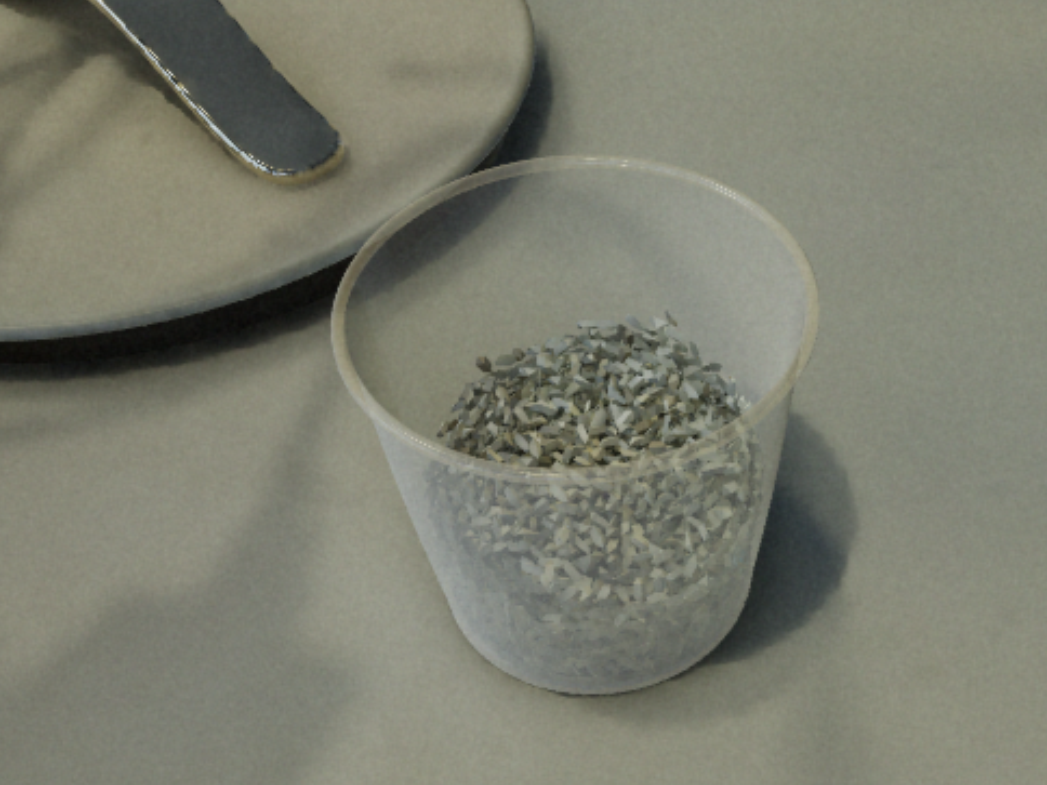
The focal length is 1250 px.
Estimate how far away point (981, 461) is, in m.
0.242
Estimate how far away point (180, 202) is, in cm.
27.1
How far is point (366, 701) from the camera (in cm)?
20.8
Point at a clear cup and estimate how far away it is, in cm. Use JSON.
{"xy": [606, 619], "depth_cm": 18.7}
